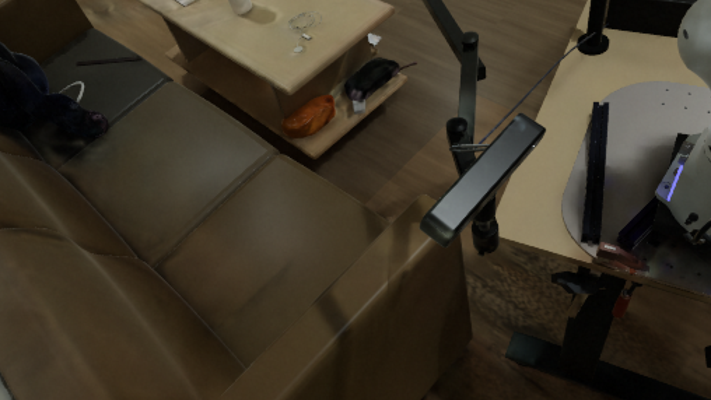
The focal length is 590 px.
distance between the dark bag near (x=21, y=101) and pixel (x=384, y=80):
1.2 meters
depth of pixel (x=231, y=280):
1.5 meters
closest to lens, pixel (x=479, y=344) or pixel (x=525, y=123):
pixel (x=525, y=123)
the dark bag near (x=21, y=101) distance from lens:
1.8 meters
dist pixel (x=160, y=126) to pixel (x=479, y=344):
1.2 meters
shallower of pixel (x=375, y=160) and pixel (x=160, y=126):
pixel (x=160, y=126)
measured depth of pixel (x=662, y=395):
1.4 meters
